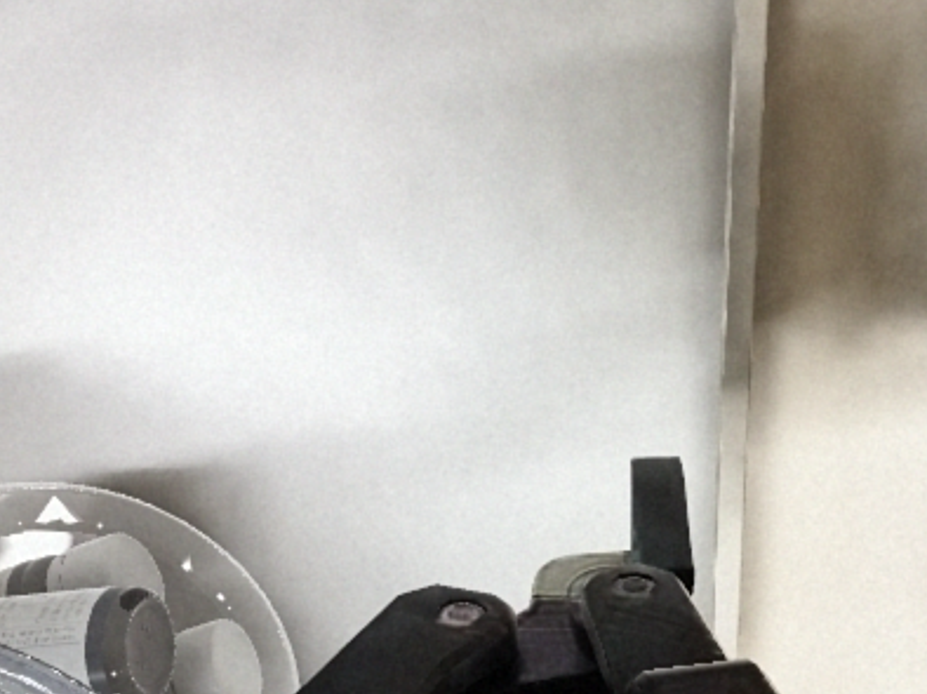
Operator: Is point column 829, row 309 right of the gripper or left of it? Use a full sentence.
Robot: The lateral correction needed for point column 829, row 309 is to the right.
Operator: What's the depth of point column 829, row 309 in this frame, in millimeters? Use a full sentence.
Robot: The camera sees point column 829, row 309 at a depth of 236 mm.
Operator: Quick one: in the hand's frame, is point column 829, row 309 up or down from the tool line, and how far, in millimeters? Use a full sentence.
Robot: For the arm to point straight at point column 829, row 309, its up/down shift in the gripper's own frame is 12 mm up.
